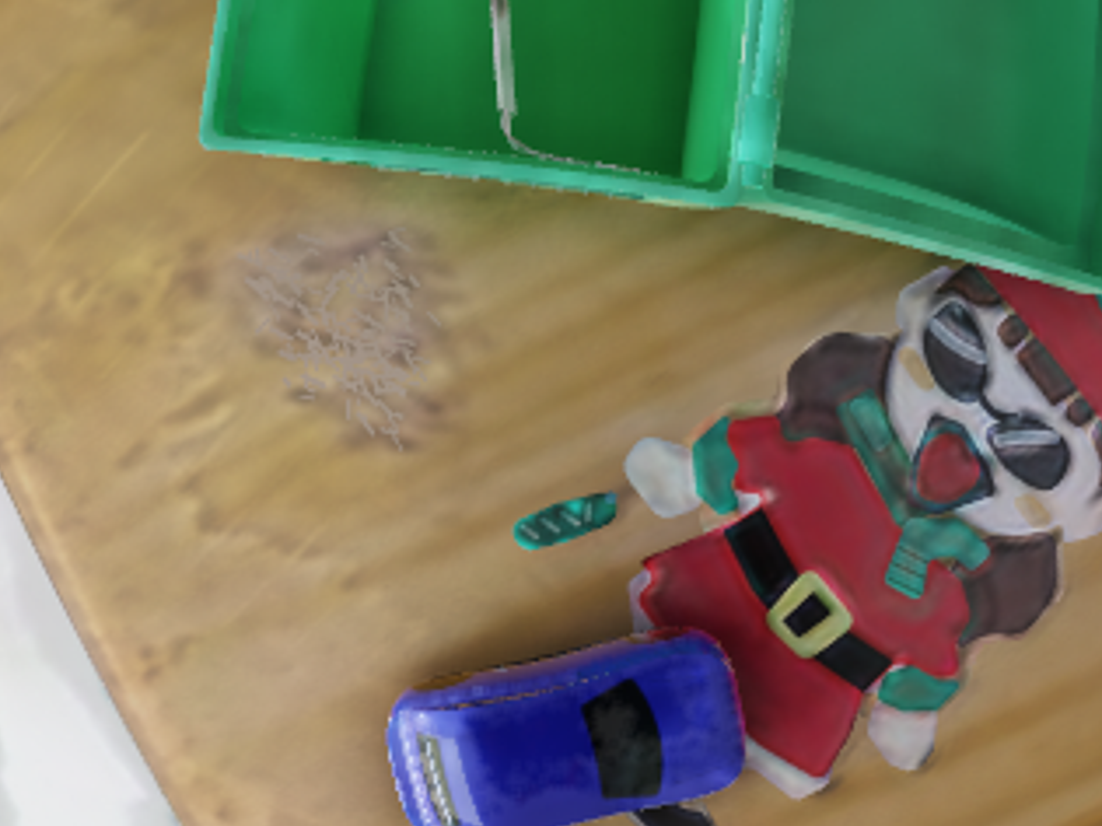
Q: Width of the toy car at (x=502, y=761) greater than 2 cm? (yes/no)
A: yes
Q: Actual length of the toy car at (x=502, y=761), please.
A: 6.7 cm
Q: Depth estimate for the toy car at (x=502, y=761), please.
A: 19.7 cm
